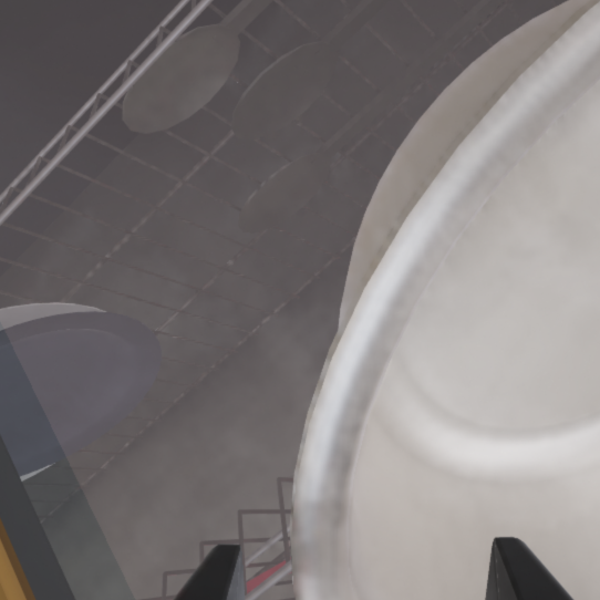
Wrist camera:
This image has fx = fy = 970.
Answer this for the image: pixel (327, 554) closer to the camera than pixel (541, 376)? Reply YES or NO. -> YES
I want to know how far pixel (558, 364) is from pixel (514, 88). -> ~104 millimetres
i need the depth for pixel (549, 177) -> ~163 millimetres
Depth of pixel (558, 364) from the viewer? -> ~185 millimetres
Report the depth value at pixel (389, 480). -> ~166 millimetres
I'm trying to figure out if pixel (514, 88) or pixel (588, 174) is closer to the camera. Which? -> Pixel (514, 88)
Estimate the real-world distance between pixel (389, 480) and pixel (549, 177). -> ~58 millimetres
